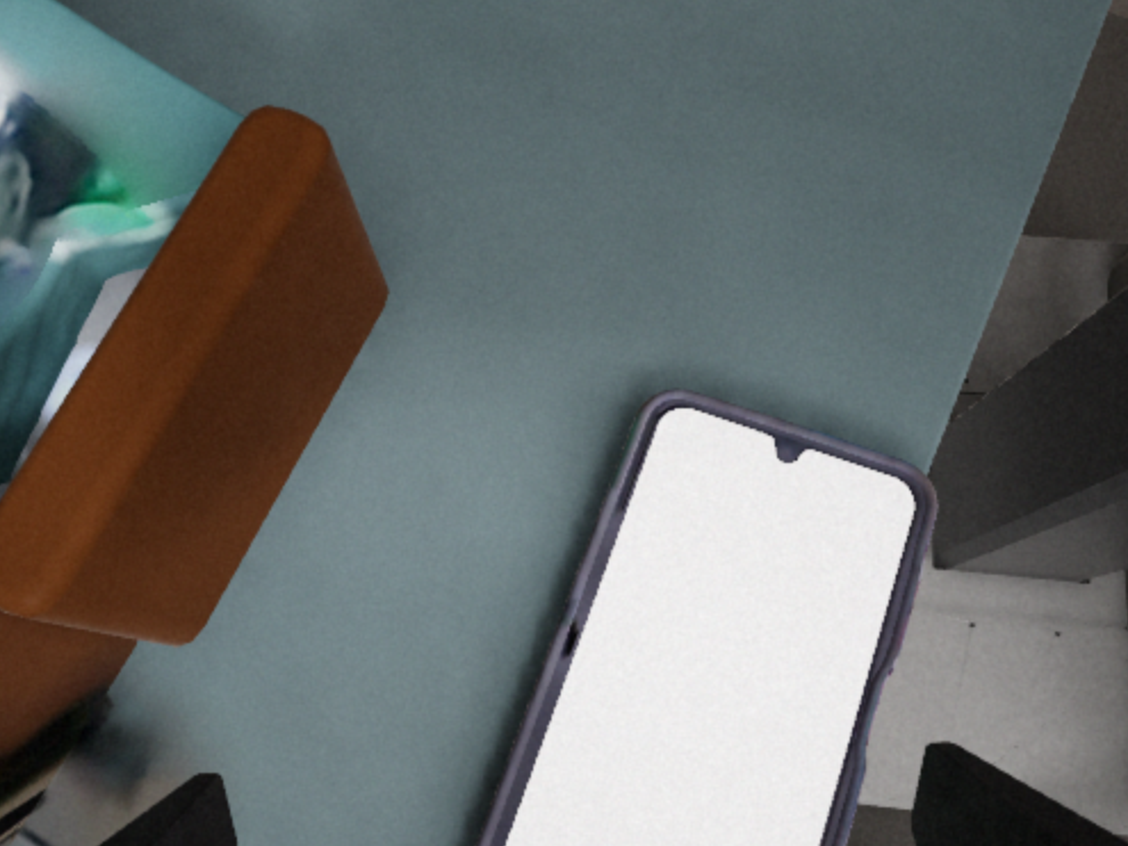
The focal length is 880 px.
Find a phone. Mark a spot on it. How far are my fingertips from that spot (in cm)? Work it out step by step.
Where the fingertips would meet: at (566, 795), depth ≈ 11.1 cm
Phone: at (757, 523), depth ≈ 22.2 cm
Ahead = object depth - fingertip depth = 22.2 - 11.1 = 11.1 cm
Right of the fingertips ≈ 5.6 cm
Down from the fingertips ≈ -3.0 cm
Total distance = √(ahead² + right² + down²) = √(11.1² + 5.6² + (-3.0)²) = 12.8 cm
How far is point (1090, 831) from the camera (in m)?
0.081
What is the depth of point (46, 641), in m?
0.195
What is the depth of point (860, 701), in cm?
20.9
